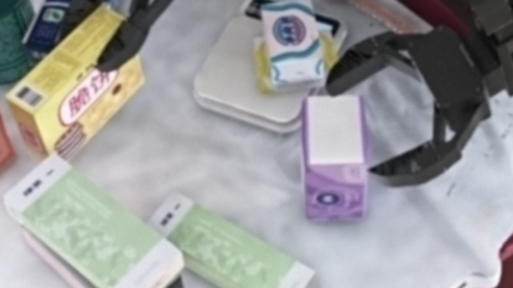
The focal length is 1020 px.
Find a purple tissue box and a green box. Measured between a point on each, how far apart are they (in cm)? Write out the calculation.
Purple tissue box: at (325, 194), depth ≈ 110.1 cm
Green box: at (102, 253), depth ≈ 101.0 cm
Gap in the image plane ≈ 22.6 cm
Depth gap = 110.1 - 101.0 = 9.1 cm
Straight-line distance = √(gap in the image plane² + depth gap²) = √(22.6² + 9.1²) = 24.4 cm
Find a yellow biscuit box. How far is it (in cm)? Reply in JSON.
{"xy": [47, 122], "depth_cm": 108.3}
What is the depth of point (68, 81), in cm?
108.2
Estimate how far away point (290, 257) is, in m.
1.081
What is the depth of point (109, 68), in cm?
111.9
